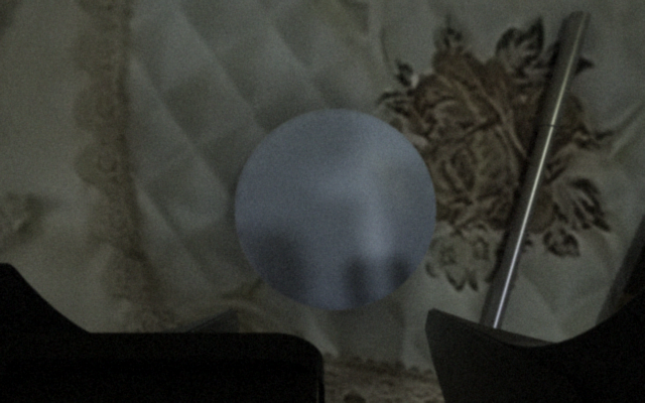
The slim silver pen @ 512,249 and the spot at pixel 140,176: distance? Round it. 17 cm.
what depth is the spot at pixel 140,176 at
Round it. 19 cm.
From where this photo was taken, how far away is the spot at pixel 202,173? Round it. 19 cm.
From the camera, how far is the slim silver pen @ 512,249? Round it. 18 cm.
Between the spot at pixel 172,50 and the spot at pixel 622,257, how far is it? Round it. 22 cm.
